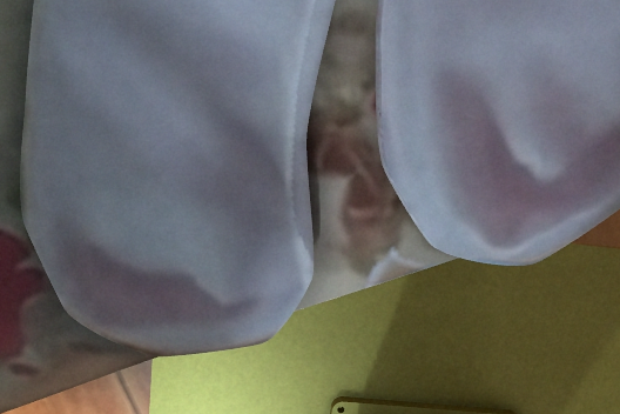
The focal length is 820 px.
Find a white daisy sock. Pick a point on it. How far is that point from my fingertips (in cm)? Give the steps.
Where the fingertips would meet: at (319, 170), depth ≈ 10.5 cm
White daisy sock: at (209, 147), depth ≈ 22.2 cm
Ahead = object depth - fingertip depth = 22.2 - 10.5 = 11.7 cm
Right of the fingertips ≈ -3.4 cm
Down from the fingertips ≈ -2.7 cm
Straight-line distance = sqrt(ahead^2 + right^2 + down^2) = sqrt(11.7^2 + (-3.4)^2 + (-2.7)^2) = 12.5 cm
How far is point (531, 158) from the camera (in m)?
0.23
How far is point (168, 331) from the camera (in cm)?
23.6
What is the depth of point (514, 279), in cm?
72.7
